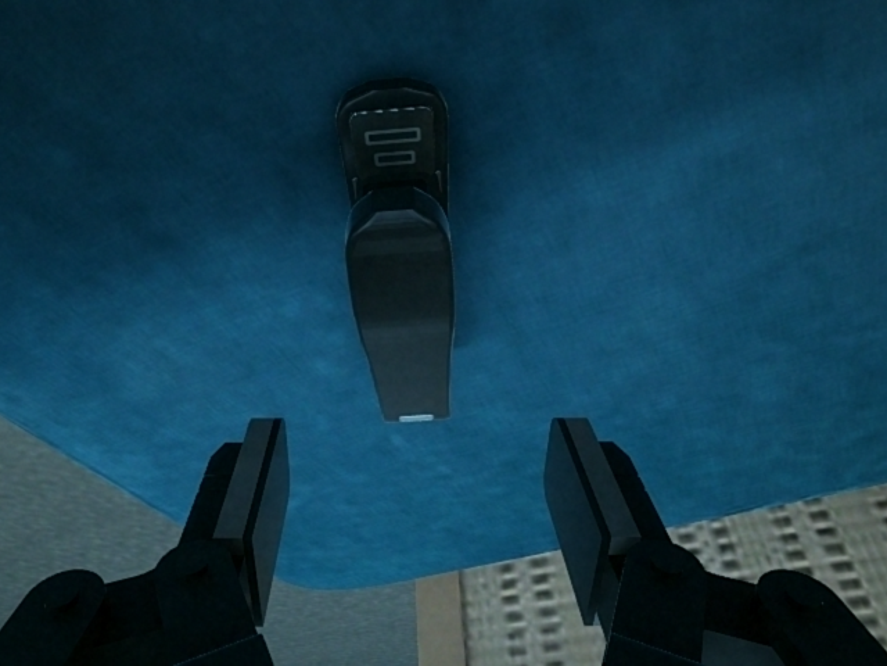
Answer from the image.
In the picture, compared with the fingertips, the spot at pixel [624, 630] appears lower.
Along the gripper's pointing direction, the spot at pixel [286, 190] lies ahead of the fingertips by 9.8cm.
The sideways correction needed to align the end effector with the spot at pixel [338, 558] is 3.8cm to the left.
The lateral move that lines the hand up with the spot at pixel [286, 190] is 4.0cm to the left.
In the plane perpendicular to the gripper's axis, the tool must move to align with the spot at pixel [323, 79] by 2.5cm to the left and 6.6cm up.
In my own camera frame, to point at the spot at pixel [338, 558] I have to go down.
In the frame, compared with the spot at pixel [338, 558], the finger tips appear higher.
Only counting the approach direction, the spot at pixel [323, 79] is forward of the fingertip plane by 8.5cm.
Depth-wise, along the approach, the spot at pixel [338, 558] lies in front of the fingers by 19.7cm.
